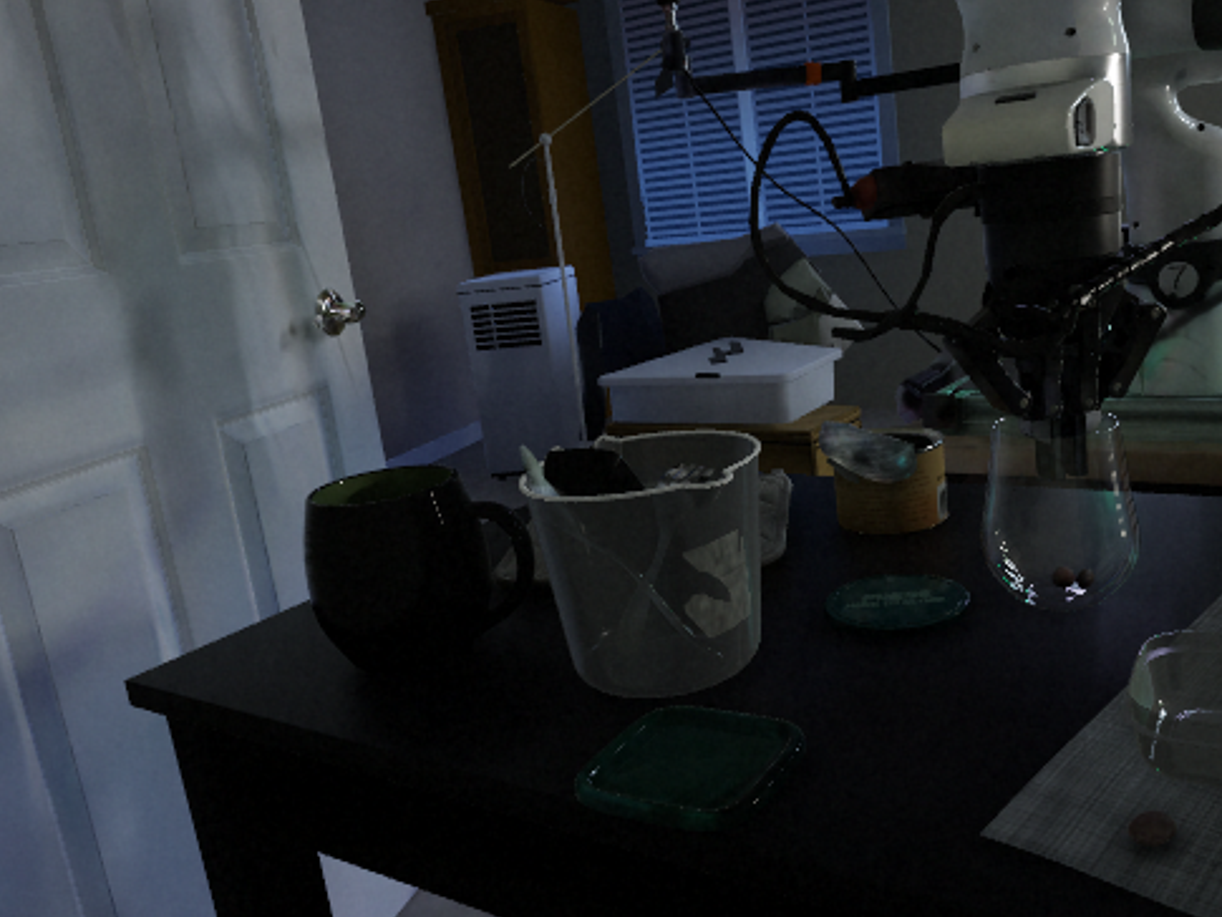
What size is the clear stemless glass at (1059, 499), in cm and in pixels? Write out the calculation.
Actual span ≈ 10.0 cm
Endpoints: (1058, 438), (1062, 609)
Span in pixels = √((1062 - 1058)² + (609 - 438)²) = 171 px
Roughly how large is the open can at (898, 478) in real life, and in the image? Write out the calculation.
Actual span ≈ 8.1 cm
Endpoints: (833, 478), (944, 478)
Span in pixels = 944 - 833 = 111 px
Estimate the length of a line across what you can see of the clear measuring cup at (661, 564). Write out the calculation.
Actual span ≈ 11.4 cm
Endpoints: (544, 564), (760, 564)
Span in pixels = 760 - 544 = 216 px
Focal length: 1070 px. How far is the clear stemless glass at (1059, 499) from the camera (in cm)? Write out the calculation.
Distance from the camera = focal length × actual span / span in pixels = 1070 × 10.0 / 171 = 62.6 cm
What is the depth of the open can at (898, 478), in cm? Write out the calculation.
Distance from the camera = focal length × actual span / span in pixels = 1070 × 8.1 / 111 = 78.1 cm
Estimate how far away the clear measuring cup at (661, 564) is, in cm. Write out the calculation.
Distance from the camera = focal length × actual span / span in pixels = 1070 × 11.4 / 216 = 56.5 cm
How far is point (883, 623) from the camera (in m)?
0.615
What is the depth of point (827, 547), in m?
0.771
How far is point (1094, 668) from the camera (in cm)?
54.8
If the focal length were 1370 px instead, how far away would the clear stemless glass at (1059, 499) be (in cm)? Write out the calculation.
Distance from the camera = focal length × actual span / span in pixels = 1370 × 10.0 / 171 = 80.1 cm
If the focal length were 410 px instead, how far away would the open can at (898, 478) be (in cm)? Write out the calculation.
Distance from the camera = focal length × actual span / span in pixels = 410 × 8.1 / 111 = 29.9 cm
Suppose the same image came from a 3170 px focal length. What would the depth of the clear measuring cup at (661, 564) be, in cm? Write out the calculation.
Distance from the camera = focal length × actual span / span in pixels = 3170 × 11.4 / 216 = 167.3 cm
